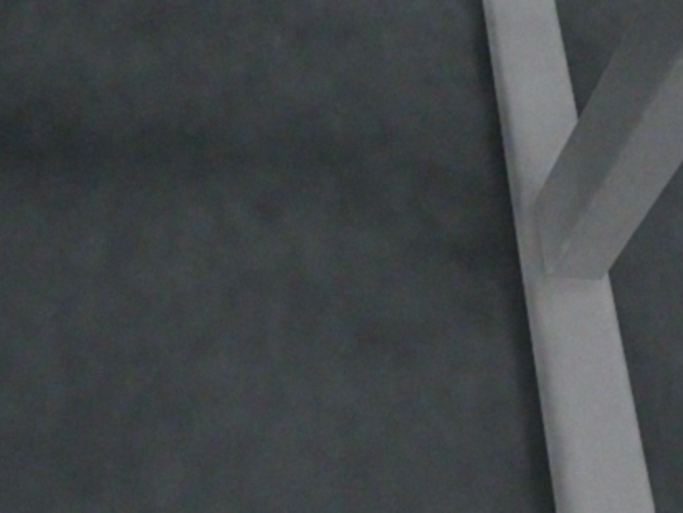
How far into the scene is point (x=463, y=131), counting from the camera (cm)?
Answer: roughly 110.0 centimetres
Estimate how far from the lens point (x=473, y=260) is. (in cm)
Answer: roughly 101.8 centimetres
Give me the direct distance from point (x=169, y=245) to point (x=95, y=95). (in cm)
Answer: roughly 17.0 centimetres
